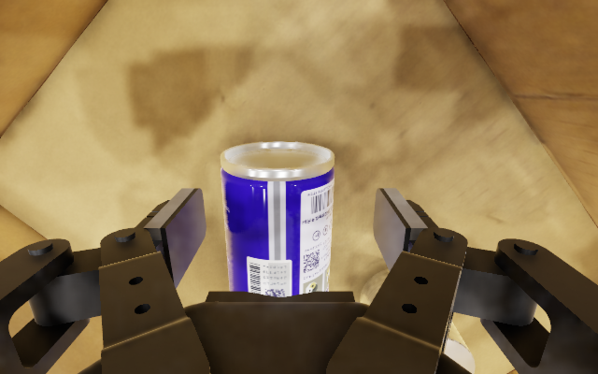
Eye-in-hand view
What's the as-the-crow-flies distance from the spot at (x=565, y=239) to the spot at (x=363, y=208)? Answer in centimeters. 10.7 centimeters
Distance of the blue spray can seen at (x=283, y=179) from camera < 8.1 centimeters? No
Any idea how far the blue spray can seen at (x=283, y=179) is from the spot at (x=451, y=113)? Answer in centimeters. 8.7 centimeters
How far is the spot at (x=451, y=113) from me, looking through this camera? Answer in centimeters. 14.6 centimeters
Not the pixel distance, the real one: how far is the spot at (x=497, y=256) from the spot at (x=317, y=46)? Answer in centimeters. 10.3 centimeters
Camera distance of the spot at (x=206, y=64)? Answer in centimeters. 13.9 centimeters
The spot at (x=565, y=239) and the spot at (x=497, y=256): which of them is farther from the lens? The spot at (x=565, y=239)
